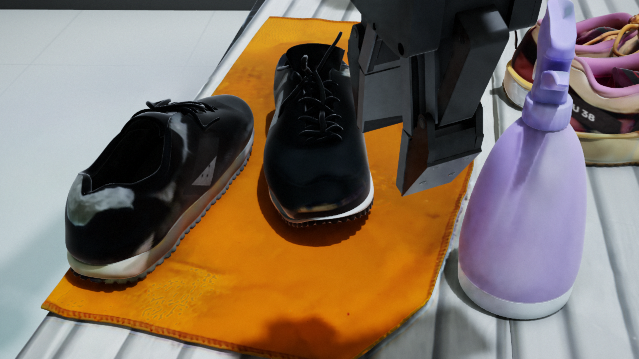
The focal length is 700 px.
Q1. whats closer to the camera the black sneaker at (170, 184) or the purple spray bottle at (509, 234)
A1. the purple spray bottle

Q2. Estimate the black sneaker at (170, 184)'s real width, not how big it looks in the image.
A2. 9.6 cm

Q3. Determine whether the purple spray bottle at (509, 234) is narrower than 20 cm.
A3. yes

